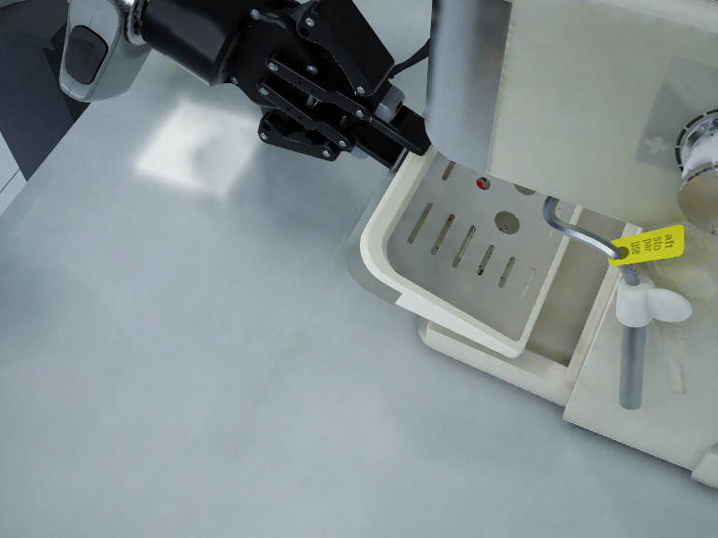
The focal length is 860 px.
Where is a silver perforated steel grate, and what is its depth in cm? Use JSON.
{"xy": [408, 257], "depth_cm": 47.6}
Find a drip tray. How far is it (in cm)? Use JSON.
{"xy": [372, 271], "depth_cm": 46.9}
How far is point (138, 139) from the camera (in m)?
0.625
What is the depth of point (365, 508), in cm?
46.8
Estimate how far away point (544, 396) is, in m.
0.498
